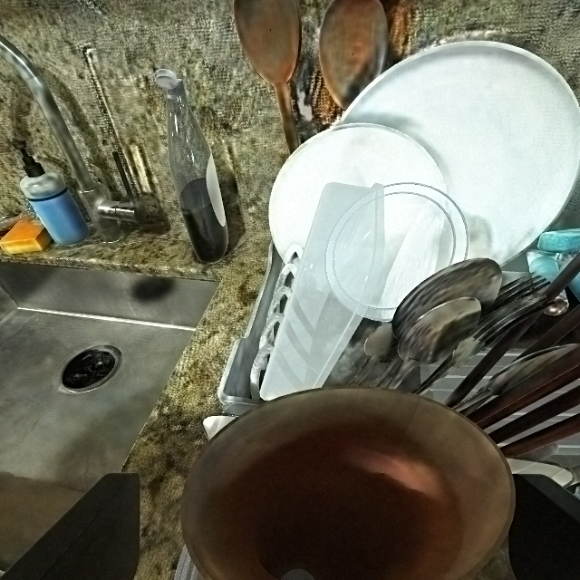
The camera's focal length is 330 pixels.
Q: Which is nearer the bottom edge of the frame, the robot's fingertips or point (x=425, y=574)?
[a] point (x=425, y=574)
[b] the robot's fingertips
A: a
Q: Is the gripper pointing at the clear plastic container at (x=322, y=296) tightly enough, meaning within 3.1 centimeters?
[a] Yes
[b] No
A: b
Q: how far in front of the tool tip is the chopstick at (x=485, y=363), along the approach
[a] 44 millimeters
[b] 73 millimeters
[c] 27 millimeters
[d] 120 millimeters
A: d
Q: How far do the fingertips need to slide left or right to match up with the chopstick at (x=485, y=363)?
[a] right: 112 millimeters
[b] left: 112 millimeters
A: a
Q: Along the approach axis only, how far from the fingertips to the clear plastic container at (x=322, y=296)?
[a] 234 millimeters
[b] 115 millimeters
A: b
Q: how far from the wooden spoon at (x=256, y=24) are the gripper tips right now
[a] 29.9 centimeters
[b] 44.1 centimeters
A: b
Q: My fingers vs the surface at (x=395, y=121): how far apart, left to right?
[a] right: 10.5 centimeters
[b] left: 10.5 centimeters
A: a
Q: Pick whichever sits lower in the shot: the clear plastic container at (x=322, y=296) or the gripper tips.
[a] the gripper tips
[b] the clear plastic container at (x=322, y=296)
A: a
